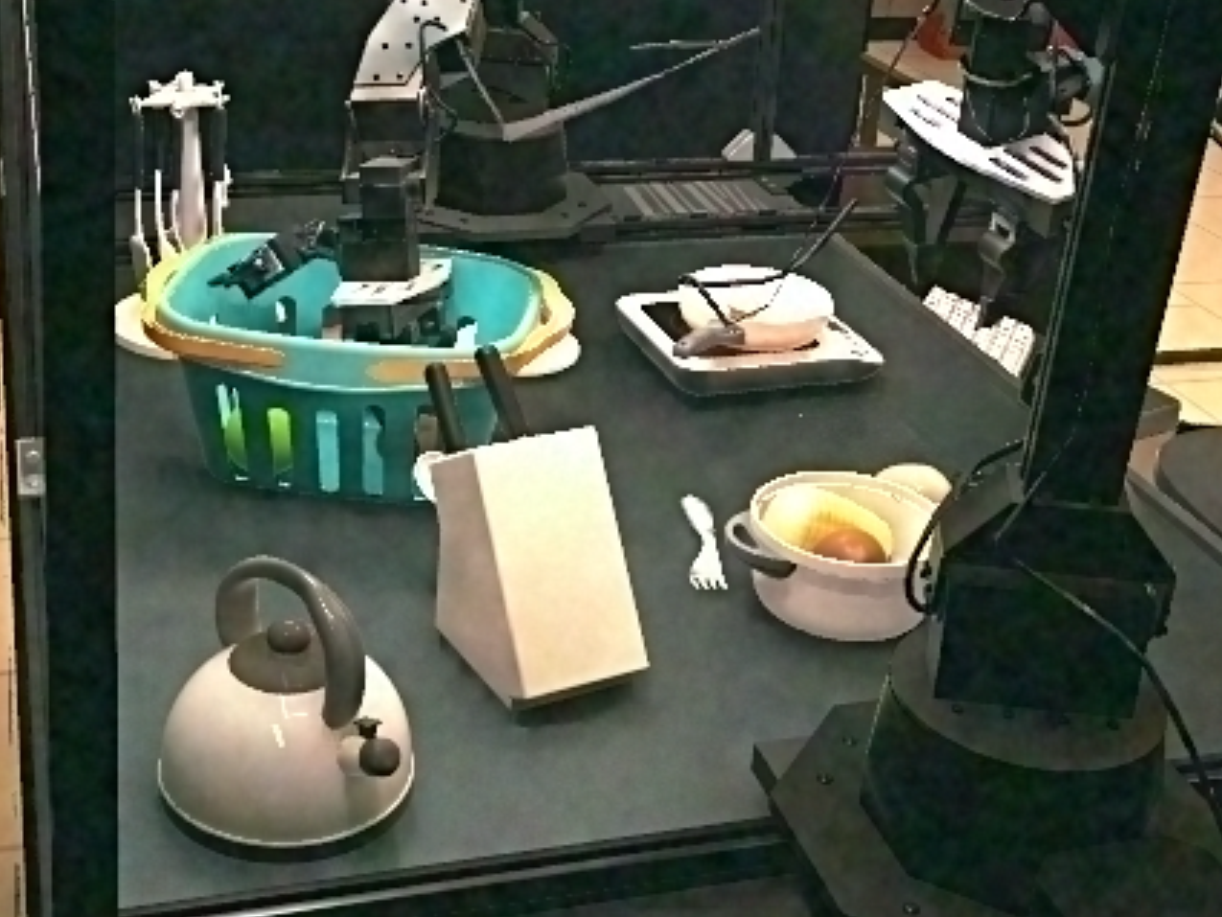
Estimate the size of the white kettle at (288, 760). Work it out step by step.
Physical span ≈ 12.9 cm
Edges: (250, 861), (347, 606)
Apparent span = sqrt((347 - 250)^2 + (861 - 606)^2) = 273 px
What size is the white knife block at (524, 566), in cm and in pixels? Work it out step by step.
Physical span ≈ 14.1 cm
Edges: (497, 445), (554, 701)
Apparent span = sqrt((554 - 497)^2 + (701 - 445)^2) = 262 px
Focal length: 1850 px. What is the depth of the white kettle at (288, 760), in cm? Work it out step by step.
Depth = focal length * physical span / apparent span = 1850 * 12.9 / 273 = 87.4 cm
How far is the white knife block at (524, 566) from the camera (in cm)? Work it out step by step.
Depth = focal length * physical span / apparent span = 1850 * 14.1 / 262 = 99.6 cm
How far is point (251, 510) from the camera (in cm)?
119.2
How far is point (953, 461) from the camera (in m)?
1.31
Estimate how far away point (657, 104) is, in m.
1.92
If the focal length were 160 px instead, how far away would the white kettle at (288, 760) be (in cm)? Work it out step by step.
Depth = focal length * physical span / apparent span = 160 * 12.9 / 273 = 7.6 cm
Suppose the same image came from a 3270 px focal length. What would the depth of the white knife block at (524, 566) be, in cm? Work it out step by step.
Depth = focal length * physical span / apparent span = 3270 * 14.1 / 262 = 176.0 cm
